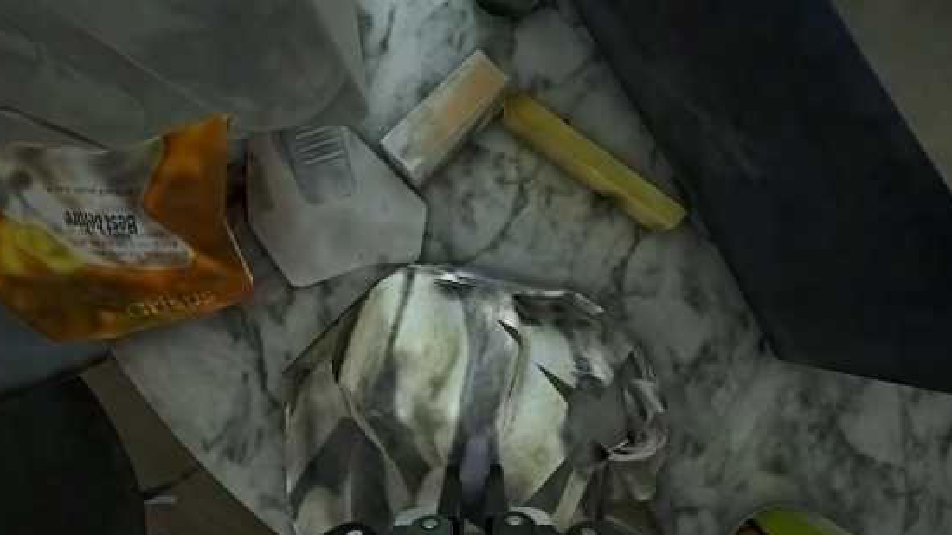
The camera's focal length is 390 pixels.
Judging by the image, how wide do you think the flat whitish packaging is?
10.0 cm
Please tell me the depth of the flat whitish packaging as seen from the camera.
22.8 cm
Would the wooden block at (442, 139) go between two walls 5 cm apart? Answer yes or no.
Yes
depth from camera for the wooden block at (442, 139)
21.2 cm
